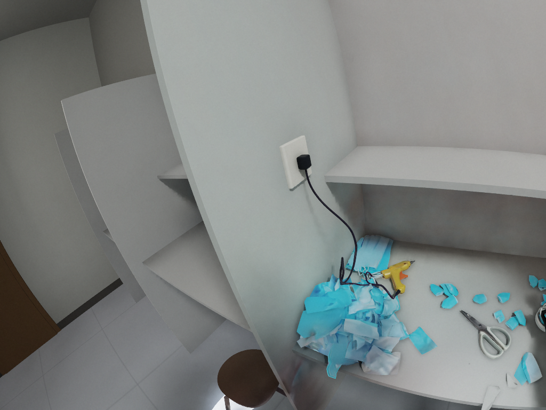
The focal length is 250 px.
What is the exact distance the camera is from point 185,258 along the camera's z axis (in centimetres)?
107.3

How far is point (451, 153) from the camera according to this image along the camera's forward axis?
0.55 meters

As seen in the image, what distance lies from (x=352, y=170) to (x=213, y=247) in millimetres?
759

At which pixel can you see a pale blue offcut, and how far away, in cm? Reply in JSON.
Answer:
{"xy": [378, 361], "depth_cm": 45.6}

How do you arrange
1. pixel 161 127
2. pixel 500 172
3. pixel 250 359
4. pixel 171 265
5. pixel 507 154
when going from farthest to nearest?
pixel 161 127, pixel 171 265, pixel 250 359, pixel 507 154, pixel 500 172

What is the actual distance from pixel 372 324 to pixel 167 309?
3.815 feet

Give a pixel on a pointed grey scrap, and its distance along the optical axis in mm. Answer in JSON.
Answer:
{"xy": [489, 386], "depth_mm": 282}

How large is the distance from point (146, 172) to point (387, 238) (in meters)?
1.11

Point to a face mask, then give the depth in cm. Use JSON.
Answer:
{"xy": [369, 258], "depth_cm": 77.8}

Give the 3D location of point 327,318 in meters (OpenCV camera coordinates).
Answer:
(0.126, 0.264, 0.530)

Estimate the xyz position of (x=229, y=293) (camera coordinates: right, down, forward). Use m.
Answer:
(-0.149, 0.302, 0.809)

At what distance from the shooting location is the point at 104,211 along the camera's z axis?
955mm

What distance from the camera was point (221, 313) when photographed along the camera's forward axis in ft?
2.39

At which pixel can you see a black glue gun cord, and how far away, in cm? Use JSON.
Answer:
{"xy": [305, 160], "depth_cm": 46.8}

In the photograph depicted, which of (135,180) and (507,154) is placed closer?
(507,154)

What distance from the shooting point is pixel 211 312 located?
1.50 m

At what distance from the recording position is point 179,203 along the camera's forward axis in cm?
128.3

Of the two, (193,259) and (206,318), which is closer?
(193,259)

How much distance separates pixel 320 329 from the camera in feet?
1.73

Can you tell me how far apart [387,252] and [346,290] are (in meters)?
0.32

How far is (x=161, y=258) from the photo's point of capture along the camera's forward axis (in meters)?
1.12
